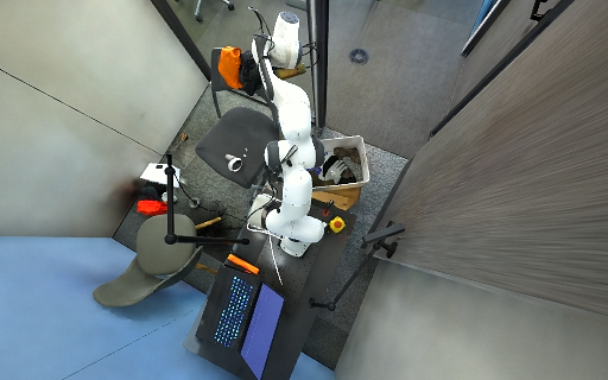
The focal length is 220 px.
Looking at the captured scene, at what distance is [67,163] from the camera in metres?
1.62

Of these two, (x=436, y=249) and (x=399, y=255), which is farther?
(x=399, y=255)

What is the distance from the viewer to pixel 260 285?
1154 millimetres

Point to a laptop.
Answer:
(227, 318)

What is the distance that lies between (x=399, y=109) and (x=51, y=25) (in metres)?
2.60

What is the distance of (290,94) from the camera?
730mm

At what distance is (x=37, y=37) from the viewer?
124.9 cm

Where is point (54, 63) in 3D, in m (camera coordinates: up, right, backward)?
(0.763, -1.508, -1.350)

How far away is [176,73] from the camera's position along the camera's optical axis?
2.11 meters

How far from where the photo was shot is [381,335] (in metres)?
1.24

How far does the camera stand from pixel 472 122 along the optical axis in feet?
3.24

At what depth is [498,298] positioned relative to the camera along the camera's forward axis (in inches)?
24.65

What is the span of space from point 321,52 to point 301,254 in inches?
47.97

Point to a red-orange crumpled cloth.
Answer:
[163,209]

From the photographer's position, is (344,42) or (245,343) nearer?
(245,343)

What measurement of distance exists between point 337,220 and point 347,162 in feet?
1.26

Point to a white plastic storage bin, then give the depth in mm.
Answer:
(330, 144), 1418 mm

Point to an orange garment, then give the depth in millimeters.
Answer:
(229,62), 1164 millimeters

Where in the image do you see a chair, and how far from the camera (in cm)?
(166, 258), 164.2 cm

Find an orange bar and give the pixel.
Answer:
[232,257]

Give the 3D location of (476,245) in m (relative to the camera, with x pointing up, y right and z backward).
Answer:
(-0.126, 0.396, -0.513)

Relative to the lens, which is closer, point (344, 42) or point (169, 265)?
point (169, 265)

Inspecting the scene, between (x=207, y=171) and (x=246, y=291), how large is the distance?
1.51 m
